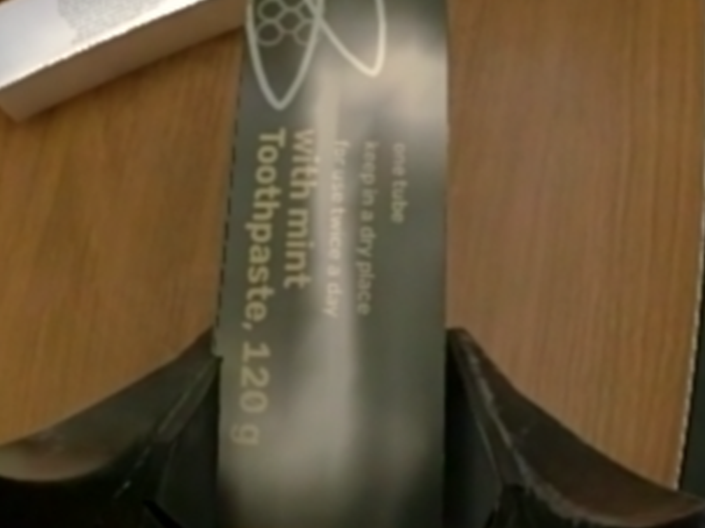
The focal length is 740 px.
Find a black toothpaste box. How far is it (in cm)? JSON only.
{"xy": [359, 373], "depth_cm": 11.6}
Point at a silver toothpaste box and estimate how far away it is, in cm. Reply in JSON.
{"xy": [68, 29], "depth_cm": 29.3}
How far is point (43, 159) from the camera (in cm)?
31.8
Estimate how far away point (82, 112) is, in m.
0.32
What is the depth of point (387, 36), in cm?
13.2
